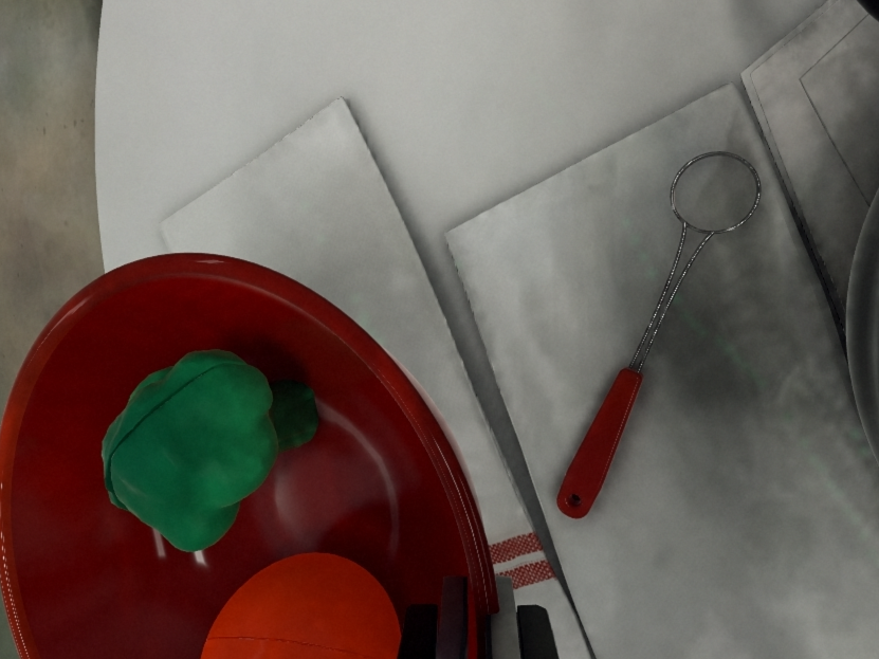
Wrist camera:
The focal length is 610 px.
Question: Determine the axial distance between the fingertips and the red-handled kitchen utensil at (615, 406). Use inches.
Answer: ~5.2 in

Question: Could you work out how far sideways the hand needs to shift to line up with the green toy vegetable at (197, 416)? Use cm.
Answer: Left 7.0 cm

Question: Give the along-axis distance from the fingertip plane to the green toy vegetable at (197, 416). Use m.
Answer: ~0.017 m

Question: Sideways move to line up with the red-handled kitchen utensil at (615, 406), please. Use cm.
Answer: Right 6.2 cm

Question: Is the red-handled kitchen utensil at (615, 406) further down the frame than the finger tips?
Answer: No

